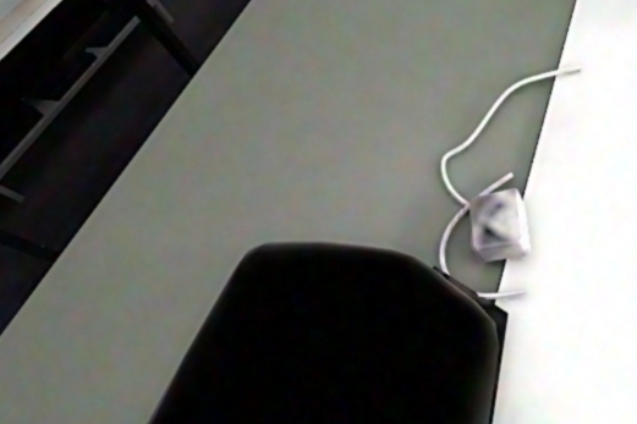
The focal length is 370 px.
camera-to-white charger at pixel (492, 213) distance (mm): 294
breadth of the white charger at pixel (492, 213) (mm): 42
